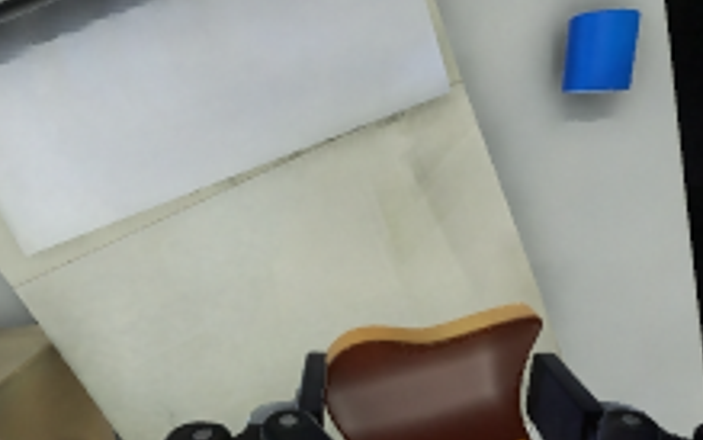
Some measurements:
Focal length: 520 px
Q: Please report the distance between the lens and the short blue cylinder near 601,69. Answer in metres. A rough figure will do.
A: 0.25 m.
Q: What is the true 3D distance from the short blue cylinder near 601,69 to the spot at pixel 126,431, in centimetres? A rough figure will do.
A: 30 cm.
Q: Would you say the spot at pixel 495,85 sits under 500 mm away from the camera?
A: Yes.
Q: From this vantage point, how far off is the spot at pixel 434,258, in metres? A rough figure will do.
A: 0.26 m.
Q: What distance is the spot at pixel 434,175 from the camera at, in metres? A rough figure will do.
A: 0.25 m.
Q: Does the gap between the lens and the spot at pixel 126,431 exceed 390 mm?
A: No.
